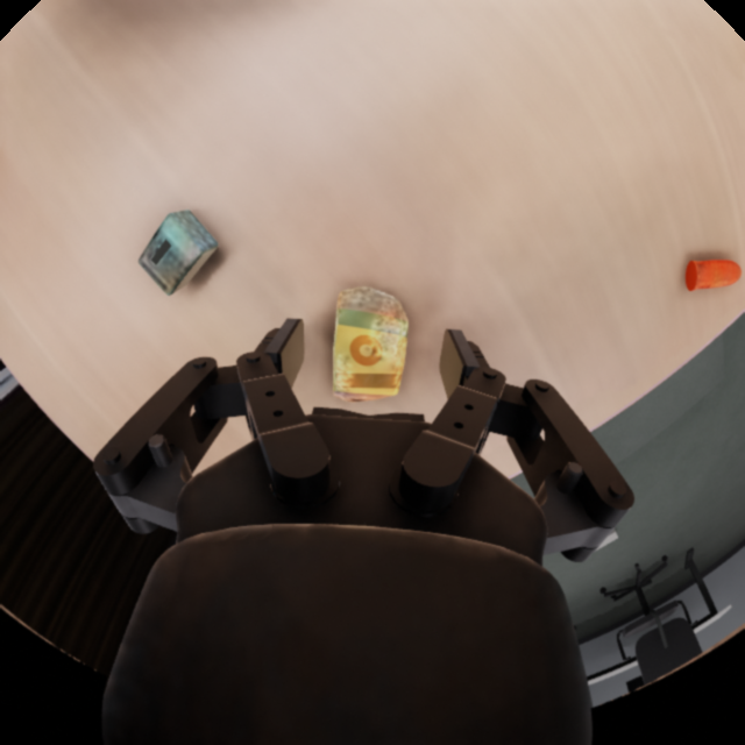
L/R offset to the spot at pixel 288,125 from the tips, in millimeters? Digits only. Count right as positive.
-39
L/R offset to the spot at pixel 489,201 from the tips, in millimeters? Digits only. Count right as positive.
53
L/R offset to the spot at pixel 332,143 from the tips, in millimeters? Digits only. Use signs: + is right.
-19
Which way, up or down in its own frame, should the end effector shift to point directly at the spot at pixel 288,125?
up
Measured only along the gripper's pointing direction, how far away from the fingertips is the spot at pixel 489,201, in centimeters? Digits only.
2.0
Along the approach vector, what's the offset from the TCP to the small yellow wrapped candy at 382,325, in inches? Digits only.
0.3
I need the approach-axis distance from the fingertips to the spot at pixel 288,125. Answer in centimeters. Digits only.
1.9
